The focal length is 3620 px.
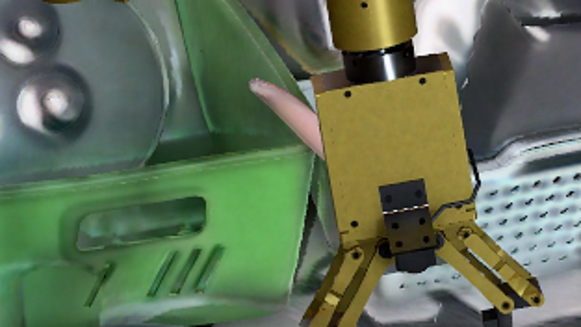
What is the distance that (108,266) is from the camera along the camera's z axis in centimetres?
273.0

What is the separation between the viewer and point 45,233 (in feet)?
8.416

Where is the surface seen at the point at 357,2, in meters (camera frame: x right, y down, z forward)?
(0.038, -0.092, 2.078)

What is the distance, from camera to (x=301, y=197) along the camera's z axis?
8.630ft

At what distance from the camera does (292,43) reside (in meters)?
2.770

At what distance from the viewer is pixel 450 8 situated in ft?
8.630

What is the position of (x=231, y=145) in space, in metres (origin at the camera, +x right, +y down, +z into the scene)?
(-0.046, -0.014, 2.794)

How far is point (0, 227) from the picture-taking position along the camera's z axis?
254.9cm

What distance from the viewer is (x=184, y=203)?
277.8 cm

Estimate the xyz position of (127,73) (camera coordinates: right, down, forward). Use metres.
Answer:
(-0.123, -0.068, 2.740)

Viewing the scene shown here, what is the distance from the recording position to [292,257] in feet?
8.732

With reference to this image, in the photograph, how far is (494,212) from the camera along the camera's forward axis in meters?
2.670
